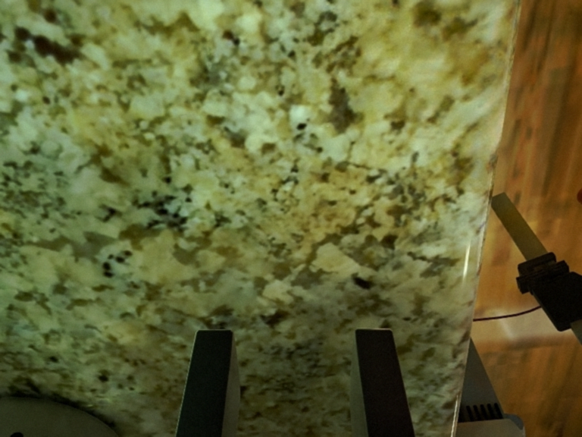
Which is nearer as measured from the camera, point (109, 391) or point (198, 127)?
point (198, 127)

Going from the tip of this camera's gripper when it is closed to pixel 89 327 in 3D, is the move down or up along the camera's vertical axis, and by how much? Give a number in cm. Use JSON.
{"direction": "down", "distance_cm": 3.2}

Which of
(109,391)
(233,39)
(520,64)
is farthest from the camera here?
(520,64)

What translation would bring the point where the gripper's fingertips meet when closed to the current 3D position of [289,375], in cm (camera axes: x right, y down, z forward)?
(-0.1, 6.8, 19.4)

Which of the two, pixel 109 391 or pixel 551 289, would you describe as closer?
pixel 109 391

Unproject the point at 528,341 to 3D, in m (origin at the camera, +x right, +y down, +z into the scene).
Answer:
(0.829, 0.430, 1.629)

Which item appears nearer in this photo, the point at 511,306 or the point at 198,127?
the point at 198,127

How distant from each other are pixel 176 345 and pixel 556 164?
1.254m

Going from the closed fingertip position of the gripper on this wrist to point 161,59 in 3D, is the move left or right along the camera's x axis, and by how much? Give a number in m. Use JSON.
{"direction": "left", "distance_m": 0.051}

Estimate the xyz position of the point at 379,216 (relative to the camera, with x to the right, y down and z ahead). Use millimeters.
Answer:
(43, -1, 226)

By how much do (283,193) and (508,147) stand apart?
1.154 meters

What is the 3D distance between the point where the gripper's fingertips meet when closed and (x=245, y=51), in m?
0.128

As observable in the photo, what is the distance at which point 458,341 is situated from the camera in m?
0.277

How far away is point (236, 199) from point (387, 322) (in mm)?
117

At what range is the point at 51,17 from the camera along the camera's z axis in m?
0.173

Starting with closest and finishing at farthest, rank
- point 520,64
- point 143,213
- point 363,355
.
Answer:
point 363,355 < point 143,213 < point 520,64

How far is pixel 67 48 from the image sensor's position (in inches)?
7.06

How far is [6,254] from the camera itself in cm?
23.4

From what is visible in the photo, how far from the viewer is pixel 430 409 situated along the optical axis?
0.314 m

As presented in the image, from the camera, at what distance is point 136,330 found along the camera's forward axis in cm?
26.6

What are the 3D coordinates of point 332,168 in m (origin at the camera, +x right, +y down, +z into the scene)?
(0.019, -0.022, 0.211)

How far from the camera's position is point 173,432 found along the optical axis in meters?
0.323

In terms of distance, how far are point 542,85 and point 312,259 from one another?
3.646 feet

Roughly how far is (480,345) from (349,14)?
5.503ft

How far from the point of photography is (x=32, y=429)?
0.278 meters

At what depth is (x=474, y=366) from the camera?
45.6 centimetres

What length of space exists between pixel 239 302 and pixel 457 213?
0.122m
